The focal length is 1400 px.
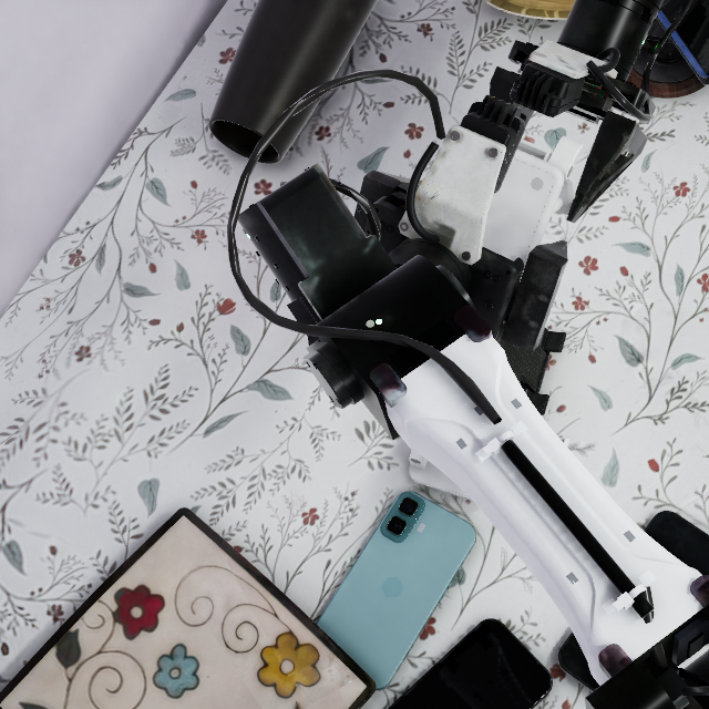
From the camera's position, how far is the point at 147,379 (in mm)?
1176

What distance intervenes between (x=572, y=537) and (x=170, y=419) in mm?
577

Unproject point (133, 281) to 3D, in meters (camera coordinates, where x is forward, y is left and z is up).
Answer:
(1.214, 0.191, 0.063)

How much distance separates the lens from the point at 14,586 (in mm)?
1119

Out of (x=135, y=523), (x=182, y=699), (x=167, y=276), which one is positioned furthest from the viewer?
(x=167, y=276)

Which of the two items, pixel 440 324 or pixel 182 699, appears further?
pixel 182 699

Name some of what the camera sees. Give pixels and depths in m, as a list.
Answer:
- teal phone (412, 586): 1.070 m

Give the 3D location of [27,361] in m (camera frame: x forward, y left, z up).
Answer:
(1.197, 0.280, -0.006)

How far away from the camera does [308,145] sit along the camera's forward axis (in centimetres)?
124.6

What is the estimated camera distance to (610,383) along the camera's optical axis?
1.123 meters

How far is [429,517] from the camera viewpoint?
1.089 meters

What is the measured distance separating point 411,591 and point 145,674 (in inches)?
8.36

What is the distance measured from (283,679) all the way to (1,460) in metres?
0.307

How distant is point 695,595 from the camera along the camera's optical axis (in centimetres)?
61.8

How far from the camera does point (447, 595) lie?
1073 mm

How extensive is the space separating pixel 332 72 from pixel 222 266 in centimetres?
19.5

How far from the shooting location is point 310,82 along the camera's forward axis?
47.23 inches

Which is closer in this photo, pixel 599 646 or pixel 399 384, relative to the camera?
pixel 599 646
